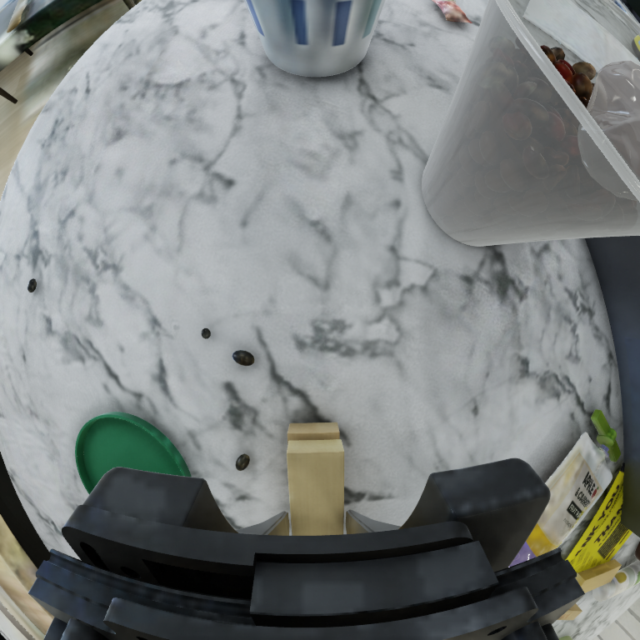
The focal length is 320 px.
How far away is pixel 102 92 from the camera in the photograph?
0.499 feet

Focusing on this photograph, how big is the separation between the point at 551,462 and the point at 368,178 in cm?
21.9

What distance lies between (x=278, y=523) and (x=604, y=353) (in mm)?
232

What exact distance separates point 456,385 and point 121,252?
0.203 metres

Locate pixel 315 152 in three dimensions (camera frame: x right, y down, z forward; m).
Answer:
(-0.002, -0.090, 0.156)

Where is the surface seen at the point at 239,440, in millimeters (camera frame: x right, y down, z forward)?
(-43, 65, 160)

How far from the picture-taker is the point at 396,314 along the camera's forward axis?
0.522ft

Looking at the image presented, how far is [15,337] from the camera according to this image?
157 mm

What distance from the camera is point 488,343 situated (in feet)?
0.526

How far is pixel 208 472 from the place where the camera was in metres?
0.161

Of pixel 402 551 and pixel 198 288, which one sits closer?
pixel 402 551

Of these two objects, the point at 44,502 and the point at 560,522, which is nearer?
the point at 560,522

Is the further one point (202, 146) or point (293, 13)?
point (202, 146)

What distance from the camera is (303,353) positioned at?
15.9 cm

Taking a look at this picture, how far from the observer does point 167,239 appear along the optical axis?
0.514ft

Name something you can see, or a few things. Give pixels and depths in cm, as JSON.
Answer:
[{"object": "wrapped sweet", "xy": [452, 16], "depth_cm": 14.5}, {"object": "tan wooden block", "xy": [303, 428], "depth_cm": 15.0}, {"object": "flat yellow packaging", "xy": [599, 545], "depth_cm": 16.5}]

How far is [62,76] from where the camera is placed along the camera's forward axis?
0.855 m

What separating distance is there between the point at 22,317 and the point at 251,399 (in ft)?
0.591
